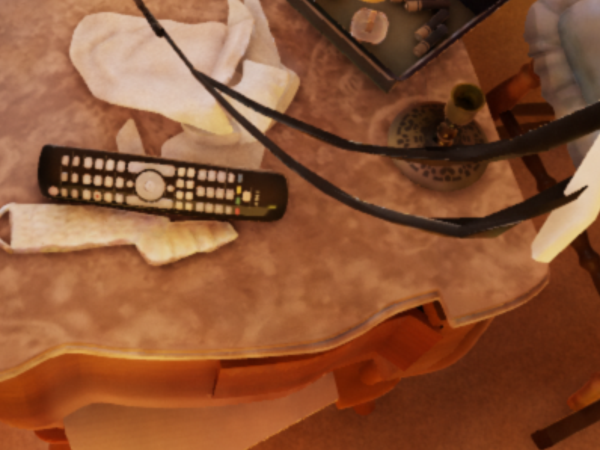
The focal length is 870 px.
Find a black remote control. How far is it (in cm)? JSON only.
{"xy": [95, 183], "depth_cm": 75.2}
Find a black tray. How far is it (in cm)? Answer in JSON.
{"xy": [370, 61], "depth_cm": 81.3}
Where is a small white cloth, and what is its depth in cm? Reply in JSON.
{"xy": [98, 228], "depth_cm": 76.0}
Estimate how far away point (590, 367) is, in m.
1.295
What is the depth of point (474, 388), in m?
1.277
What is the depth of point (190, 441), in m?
1.025
